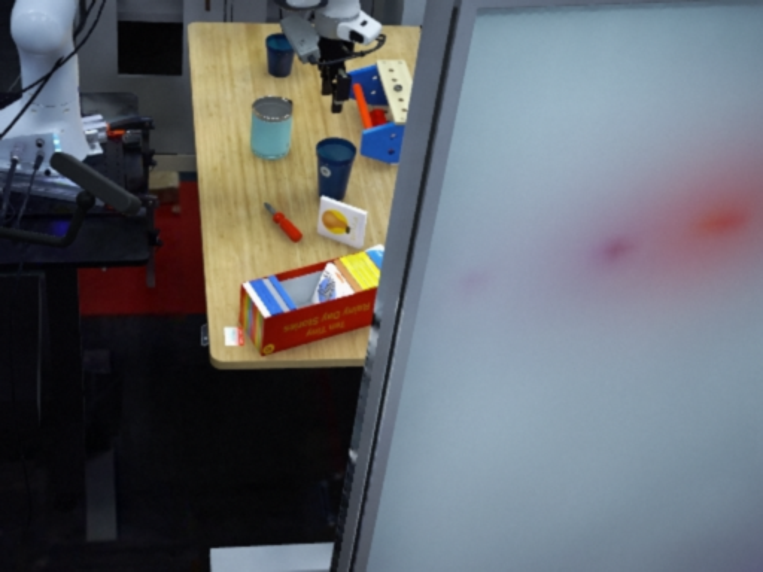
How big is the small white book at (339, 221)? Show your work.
Physical size: about 10.3 cm
Endpoints: (319, 214), (364, 231)
Size in the image = sqrt((364 - 319)^2 + (231 - 214)^2) = 48 px
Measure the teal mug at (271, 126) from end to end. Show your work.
Physical size: about 13.9 cm
Endpoints: (269, 159), (273, 96)
Size in the image = sqrt((273 - 269)^2 + (159 - 96)^2) = 63 px
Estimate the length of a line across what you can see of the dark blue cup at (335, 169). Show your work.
Physical size: about 7.0 cm
Endpoints: (317, 169), (351, 169)
Size in the image = 351 - 317 = 34 px
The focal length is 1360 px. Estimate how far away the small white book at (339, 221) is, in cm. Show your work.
Depth = focal length * physical size / size in the image = 1360 * 10.3 / 48 = 291.8 cm
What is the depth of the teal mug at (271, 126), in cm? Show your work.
Depth = focal length * physical size / size in the image = 1360 * 13.9 / 63 = 300.1 cm
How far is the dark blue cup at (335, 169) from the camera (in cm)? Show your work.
Depth = focal length * physical size / size in the image = 1360 * 7.0 / 34 = 280.0 cm
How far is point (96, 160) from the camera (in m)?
2.87
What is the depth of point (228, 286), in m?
2.66
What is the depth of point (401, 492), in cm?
201.1
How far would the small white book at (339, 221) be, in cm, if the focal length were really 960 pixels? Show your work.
Depth = focal length * physical size / size in the image = 960 * 10.3 / 48 = 206.0 cm
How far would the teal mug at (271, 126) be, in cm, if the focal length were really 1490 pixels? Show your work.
Depth = focal length * physical size / size in the image = 1490 * 13.9 / 63 = 328.7 cm
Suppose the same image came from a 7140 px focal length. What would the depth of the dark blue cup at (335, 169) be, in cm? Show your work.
Depth = focal length * physical size / size in the image = 7140 * 7.0 / 34 = 1470.0 cm
